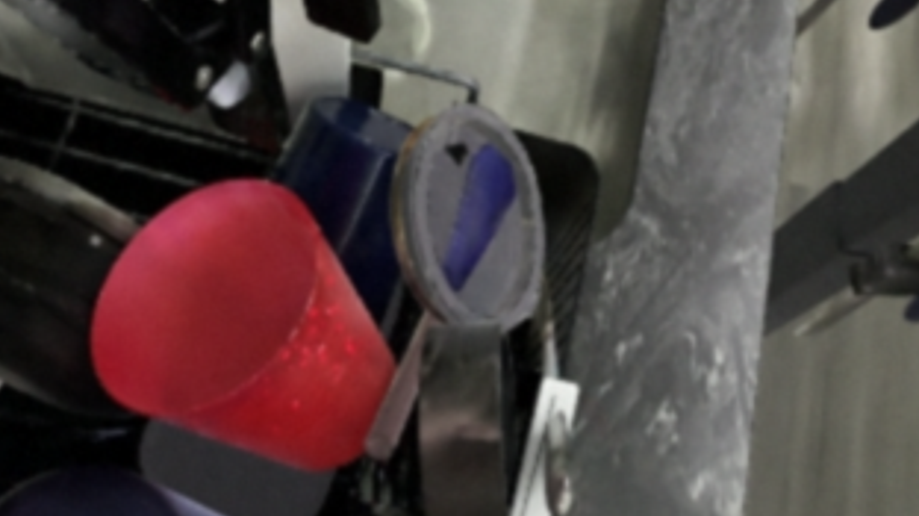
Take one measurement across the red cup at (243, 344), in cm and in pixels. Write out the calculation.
Actual size ≈ 7.6 cm
Edges: (211, 439), (296, 194)
Size in the image = √((296 − 211)² + (439 − 194)²) = 259 px
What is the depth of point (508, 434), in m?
0.376
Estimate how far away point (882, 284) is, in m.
0.689
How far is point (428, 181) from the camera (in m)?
0.360
